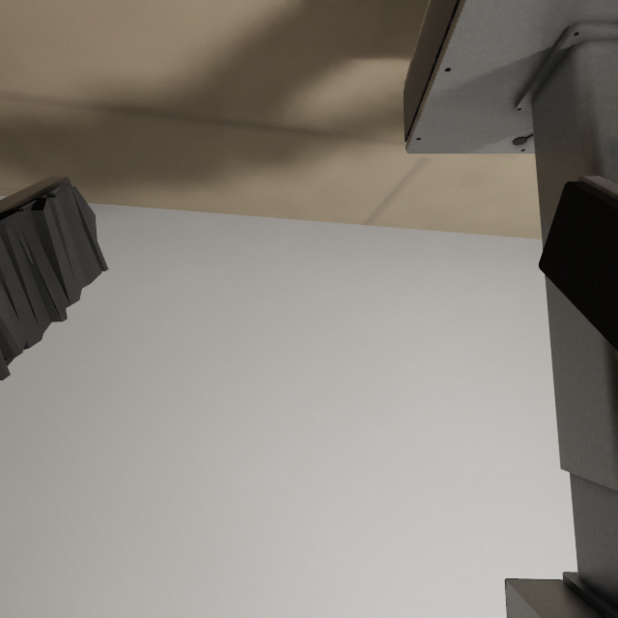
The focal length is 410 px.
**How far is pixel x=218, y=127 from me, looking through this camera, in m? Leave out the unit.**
1.565

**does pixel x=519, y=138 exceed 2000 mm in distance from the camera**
No

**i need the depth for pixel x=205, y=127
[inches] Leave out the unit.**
61.7

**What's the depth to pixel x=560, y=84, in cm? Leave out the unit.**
64.7

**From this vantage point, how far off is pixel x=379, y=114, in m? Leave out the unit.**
1.473

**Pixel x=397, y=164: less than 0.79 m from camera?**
No

